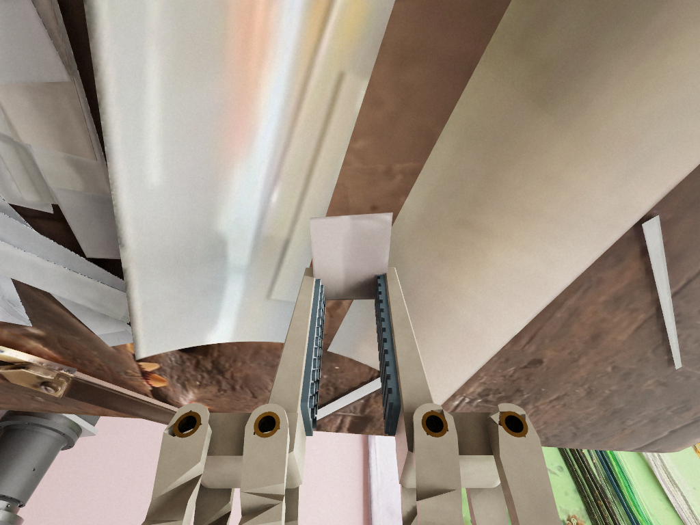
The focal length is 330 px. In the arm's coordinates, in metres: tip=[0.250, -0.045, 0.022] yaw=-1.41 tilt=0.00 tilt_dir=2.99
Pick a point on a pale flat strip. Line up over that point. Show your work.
Pale flat strip: pixel (18, 234)
Spot straight below the gripper: (350, 245)
Error right in the image ≈ -0.148 m
Error up in the image ≈ 0.009 m
Image right, in the arm's axes = (cos(yaw), sin(yaw)) = (cos(-1.41), sin(-1.41)) = (0.160, -0.987)
Image up, in the arm's axes = (-sin(yaw), cos(yaw)) = (0.987, 0.160)
Move = error right × image right + error up × image up = -0.148 × (0.160, -0.987) + 0.009 × (0.987, 0.160) = (-0.015, 0.148) m
Target = tip + move = (0.250, -0.045) + (-0.015, 0.148) = (0.235, 0.103) m
Distance to move = √((-0.015)² + 0.148²) = 0.149 m
Already lined up (within 0.02 m)? 0.149 ≥ 0.02, so no
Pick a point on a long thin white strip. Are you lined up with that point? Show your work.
Long thin white strip: pixel (359, 393)
Spot straight below the gripper: (350, 245)
Error right in the image ≈ 0.007 m
Error up in the image ≈ -0.132 m
Image right, in the arm's axes = (cos(yaw), sin(yaw)) = (cos(-1.41), sin(-1.41)) = (0.160, -0.987)
Image up, in the arm's axes = (-sin(yaw), cos(yaw)) = (0.987, 0.160)
Move = error right × image right + error up × image up = 0.007 × (0.160, -0.987) + (-0.132) × (0.987, 0.160) = (-0.129, -0.028) m
Target = tip + move = (0.250, -0.045) + (-0.129, -0.028) = (0.121, -0.073) m
Distance to move = √((-0.129)² + (-0.028)²) = 0.132 m
Lined up (within 0.02 m)? 0.132 ≥ 0.02, so no
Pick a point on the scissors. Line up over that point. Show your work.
Scissors: pixel (84, 390)
Spot straight below the gripper: (350, 245)
Error right in the image ≈ -0.180 m
Error up in the image ≈ -0.115 m
Image right, in the arm's axes = (cos(yaw), sin(yaw)) = (cos(-1.41), sin(-1.41)) = (0.160, -0.987)
Image up, in the arm's axes = (-sin(yaw), cos(yaw)) = (0.987, 0.160)
Move = error right × image right + error up × image up = -0.180 × (0.160, -0.987) + (-0.115) × (0.987, 0.160) = (-0.142, 0.159) m
Target = tip + move = (0.250, -0.045) + (-0.142, 0.159) = (0.108, 0.114) m
Distance to move = √((-0.142)² + 0.159²) = 0.213 m
Already lined up (within 0.02 m)? 0.213 ≥ 0.02, so no
